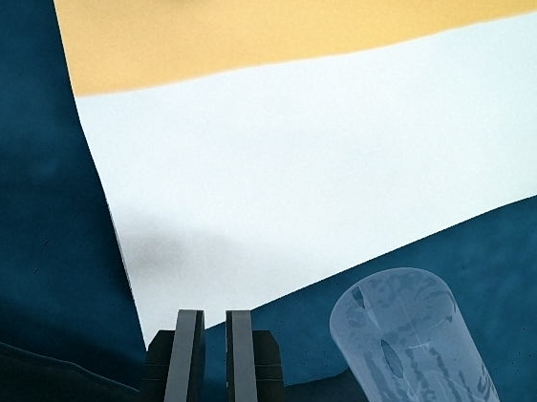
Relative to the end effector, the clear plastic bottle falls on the right.
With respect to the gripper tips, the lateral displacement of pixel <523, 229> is 17cm right.
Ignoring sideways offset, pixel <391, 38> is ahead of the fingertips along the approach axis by 8cm.
